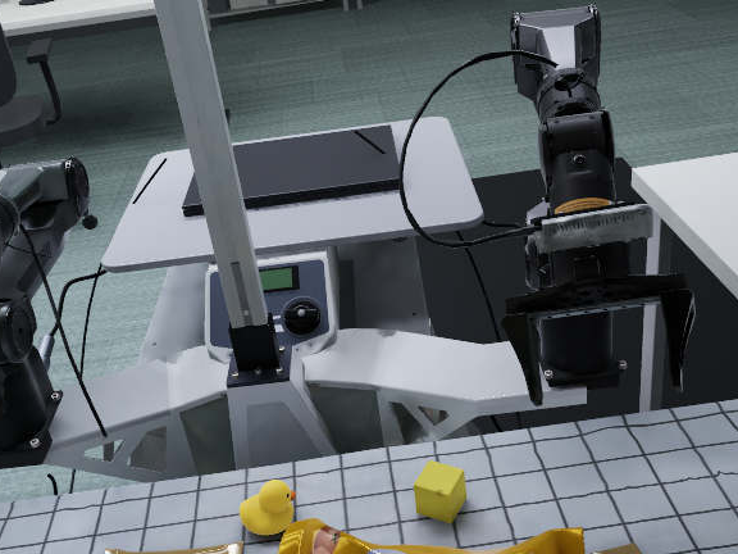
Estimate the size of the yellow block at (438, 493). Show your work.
True size: about 4.8 cm
Opposite edges: (432, 517), (447, 465)
Apparent size = sqrt((447 - 432)^2 + (517 - 465)^2) = 54 px
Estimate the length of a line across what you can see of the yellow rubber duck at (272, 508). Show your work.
True size: about 5.3 cm
Opposite edges: (247, 529), (294, 491)
Apparent size = sqrt((294 - 247)^2 + (529 - 491)^2) = 60 px
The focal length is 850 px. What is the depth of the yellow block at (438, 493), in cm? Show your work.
Distance = focal length * true size / apparent size = 850 * 4.8 / 54 = 75.6 cm
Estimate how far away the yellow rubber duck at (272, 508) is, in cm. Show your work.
Distance = focal length * true size / apparent size = 850 * 5.3 / 60 = 75.1 cm
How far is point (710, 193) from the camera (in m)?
1.30
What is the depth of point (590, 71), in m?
0.95
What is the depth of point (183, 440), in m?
1.08
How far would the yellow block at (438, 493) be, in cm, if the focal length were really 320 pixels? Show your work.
Distance = focal length * true size / apparent size = 320 * 4.8 / 54 = 28.4 cm
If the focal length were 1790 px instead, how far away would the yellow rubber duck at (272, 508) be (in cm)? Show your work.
Distance = focal length * true size / apparent size = 1790 * 5.3 / 60 = 158.1 cm
